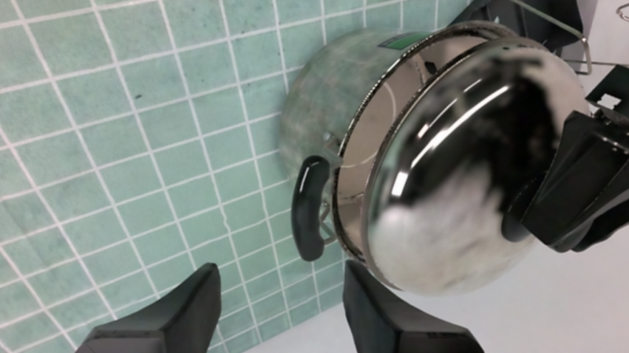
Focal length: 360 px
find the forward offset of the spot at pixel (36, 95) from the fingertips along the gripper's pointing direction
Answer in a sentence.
It's 13.1 cm.

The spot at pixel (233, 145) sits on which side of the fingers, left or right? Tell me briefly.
Left, as far as I can tell.

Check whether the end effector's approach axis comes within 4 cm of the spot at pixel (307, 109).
No.

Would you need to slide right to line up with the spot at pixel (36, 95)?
No.

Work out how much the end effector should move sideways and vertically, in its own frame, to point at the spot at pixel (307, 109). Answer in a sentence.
You'd move 2.3 cm to the right and 6.0 cm up.

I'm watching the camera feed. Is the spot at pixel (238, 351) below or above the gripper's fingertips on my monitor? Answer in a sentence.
In the shot, the spot at pixel (238, 351) is below the gripper's fingertips.

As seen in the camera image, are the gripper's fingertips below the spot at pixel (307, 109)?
Yes.

